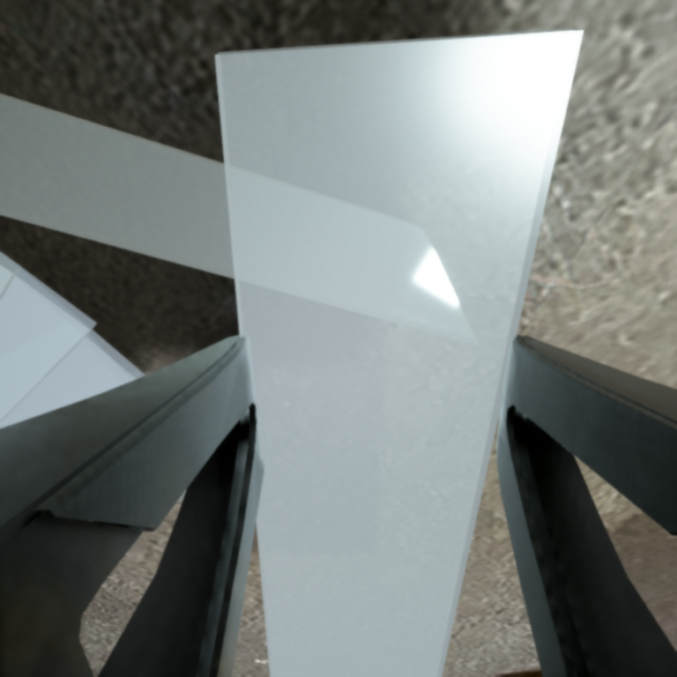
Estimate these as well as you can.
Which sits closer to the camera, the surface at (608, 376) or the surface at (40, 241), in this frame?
surface at (608, 376)

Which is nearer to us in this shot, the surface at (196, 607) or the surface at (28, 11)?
surface at (196, 607)

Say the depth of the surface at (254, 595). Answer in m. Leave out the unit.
0.191

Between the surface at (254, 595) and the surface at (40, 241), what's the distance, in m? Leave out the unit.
0.133

